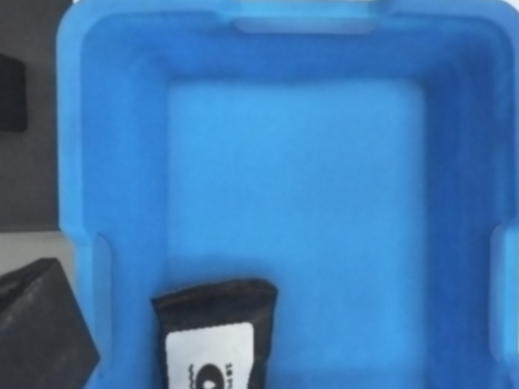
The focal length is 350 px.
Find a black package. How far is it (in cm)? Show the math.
Location: (191, 355)
Edge pixels: (160, 376), (266, 376)
Size in the image = 266 - 160 = 106 px
Actual size ≈ 6.7 cm
Depth = focal length × actual size / size in the image = 350 × 6.7 / 106 = 22.1 cm
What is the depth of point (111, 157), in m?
0.186
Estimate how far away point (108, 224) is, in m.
0.185
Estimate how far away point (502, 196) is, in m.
0.189
